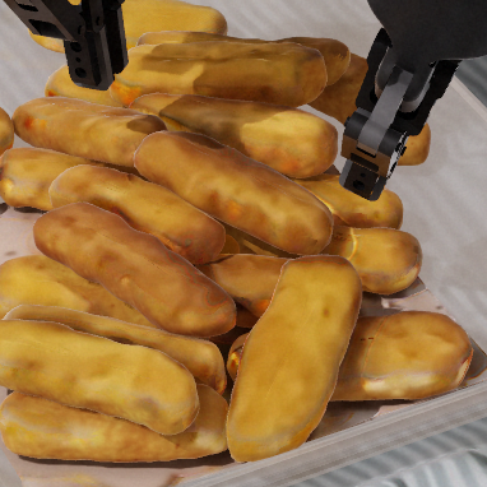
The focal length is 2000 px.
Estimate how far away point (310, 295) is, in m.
0.98
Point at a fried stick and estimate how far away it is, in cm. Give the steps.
Pixel: (223, 188)
Edge pixels: (141, 141), (331, 236)
Size in pixels = sqrt((331 - 141)^2 + (236 - 141)^2) = 212 px
Physical size: about 11.0 cm
Distance = focal length * physical size / size in pixels = 2000 * 11.0 / 212 = 103.8 cm
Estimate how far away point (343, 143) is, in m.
0.91
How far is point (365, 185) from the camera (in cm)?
97.6
